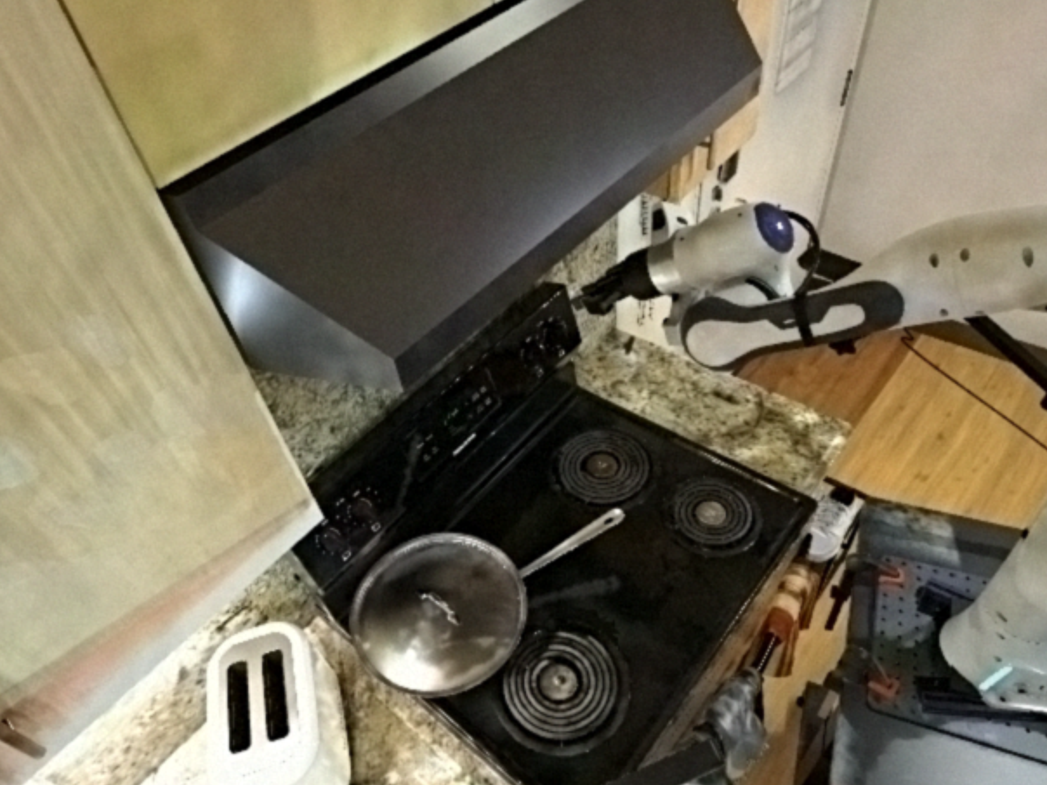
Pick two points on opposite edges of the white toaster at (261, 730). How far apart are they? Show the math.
Actual size: about 22.5 cm
Edges: (206, 737), (343, 720)
Apparent size = sqrt((343 - 206)^2 + (737 - 720)^2) = 138 px
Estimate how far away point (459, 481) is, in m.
1.449
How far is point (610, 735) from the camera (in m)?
1.135
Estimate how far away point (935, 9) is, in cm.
220.3
